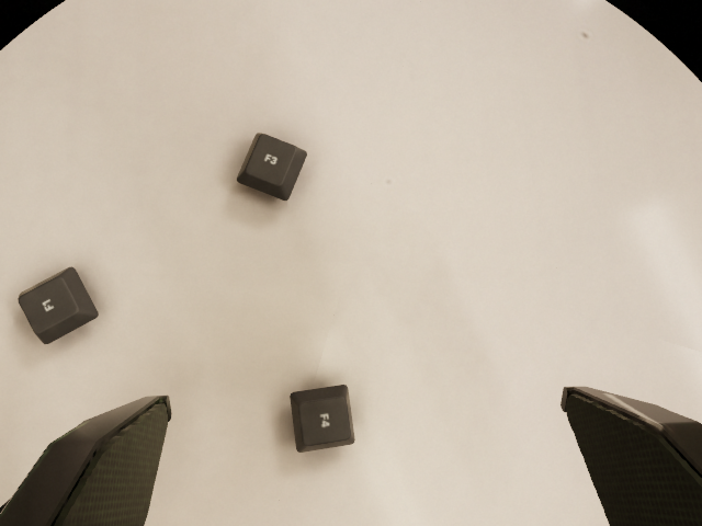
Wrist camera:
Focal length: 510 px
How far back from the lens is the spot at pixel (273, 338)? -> Approx. 0.168m.
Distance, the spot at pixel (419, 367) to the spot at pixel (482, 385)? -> Approx. 0.022m.
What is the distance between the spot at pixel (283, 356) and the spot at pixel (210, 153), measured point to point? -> Approx. 0.073m.
